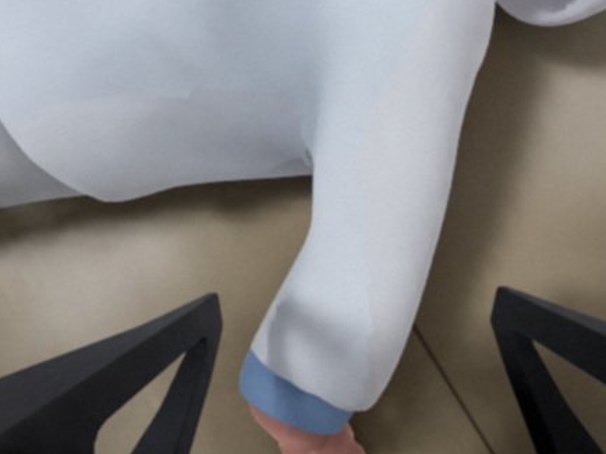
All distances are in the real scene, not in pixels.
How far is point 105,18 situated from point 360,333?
0.379 ft

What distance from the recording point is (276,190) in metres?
0.195

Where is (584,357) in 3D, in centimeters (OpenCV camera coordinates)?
(5.9, 2.7, 7.4)

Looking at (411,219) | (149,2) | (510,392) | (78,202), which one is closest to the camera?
(149,2)

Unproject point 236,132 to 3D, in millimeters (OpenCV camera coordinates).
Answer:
(-21, -31, 127)

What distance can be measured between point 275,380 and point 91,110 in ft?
0.352

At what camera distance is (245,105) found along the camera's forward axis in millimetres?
118

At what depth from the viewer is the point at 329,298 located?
5.13 inches

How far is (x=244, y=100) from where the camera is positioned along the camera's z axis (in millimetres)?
116

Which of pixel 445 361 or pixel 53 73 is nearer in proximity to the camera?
pixel 53 73

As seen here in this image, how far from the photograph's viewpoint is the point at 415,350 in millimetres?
182

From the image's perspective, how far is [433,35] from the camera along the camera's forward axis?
106 mm

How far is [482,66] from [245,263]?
162 mm

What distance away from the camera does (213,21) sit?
100mm

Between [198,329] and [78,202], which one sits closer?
[198,329]

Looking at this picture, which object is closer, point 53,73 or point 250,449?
point 53,73

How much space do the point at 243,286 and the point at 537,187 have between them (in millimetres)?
159

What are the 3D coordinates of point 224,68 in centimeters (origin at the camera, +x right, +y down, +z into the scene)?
(-2.1, -4.4, 10.8)

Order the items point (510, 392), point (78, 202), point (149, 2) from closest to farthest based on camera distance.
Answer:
point (149, 2) → point (510, 392) → point (78, 202)

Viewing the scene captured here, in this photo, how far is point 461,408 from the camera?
0.178 metres

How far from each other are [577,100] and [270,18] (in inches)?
6.78

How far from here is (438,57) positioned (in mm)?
108
